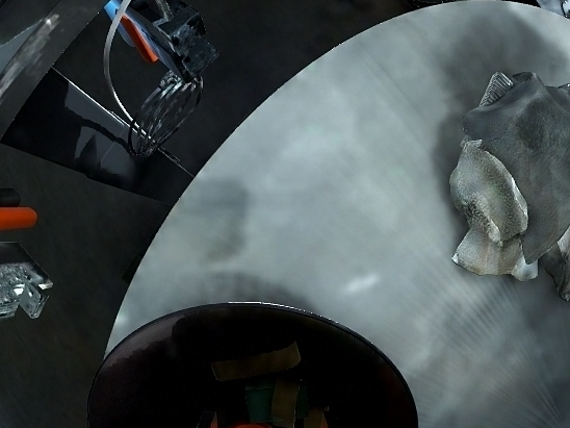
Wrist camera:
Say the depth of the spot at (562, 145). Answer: 144 mm or so.
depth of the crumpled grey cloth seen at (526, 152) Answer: Depth: 149 mm.
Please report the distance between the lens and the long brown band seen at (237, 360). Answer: About 170 mm from the camera.
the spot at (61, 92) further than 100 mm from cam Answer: yes
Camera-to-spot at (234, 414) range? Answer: Estimated at 186 mm.
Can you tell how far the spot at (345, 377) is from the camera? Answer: Looks like 183 mm.
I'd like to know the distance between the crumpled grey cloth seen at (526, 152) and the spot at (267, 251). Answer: Roughly 168 mm in a straight line.
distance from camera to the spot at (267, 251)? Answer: About 199 mm.
